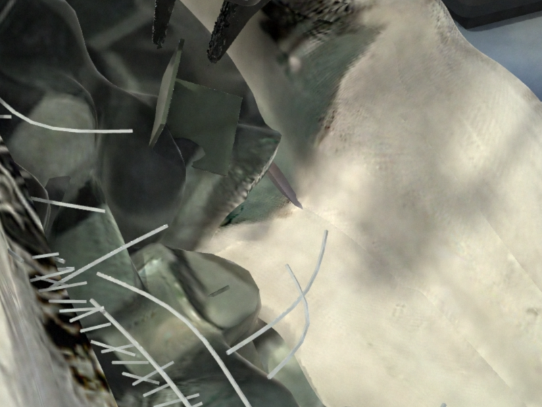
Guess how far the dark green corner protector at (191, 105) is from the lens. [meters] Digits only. 0.410
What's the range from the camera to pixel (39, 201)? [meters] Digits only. 0.305
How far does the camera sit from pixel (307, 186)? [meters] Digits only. 0.456
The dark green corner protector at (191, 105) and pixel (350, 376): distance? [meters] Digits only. 0.156
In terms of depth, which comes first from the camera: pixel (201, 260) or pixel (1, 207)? pixel (1, 207)
